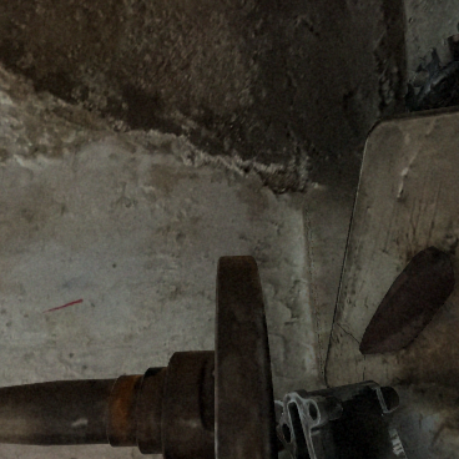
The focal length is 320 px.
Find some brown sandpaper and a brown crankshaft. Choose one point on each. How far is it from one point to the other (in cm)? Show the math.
Brown sandpaper: pixel (422, 283), depth ≈ 20.6 cm
Brown crankshaft: pixel (200, 394), depth ≈ 9.6 cm
Offset in the image plane ≈ 13.2 cm
Depth offset = 20.6 − 9.6 = 11.0 cm
Total distance = √(offset in the image plane² + depth offset²) = √(13.2² + 11.0²) = 17.2 cm
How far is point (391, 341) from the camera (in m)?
0.230
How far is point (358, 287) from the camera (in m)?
0.264
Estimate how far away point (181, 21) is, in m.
0.405
